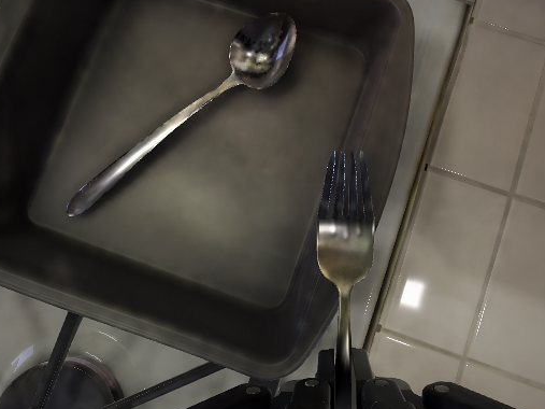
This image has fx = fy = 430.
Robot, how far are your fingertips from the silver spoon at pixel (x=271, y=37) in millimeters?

200

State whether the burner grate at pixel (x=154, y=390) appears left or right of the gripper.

left

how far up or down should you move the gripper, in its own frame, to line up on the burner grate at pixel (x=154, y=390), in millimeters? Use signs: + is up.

-37

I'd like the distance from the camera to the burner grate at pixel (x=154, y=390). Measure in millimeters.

257

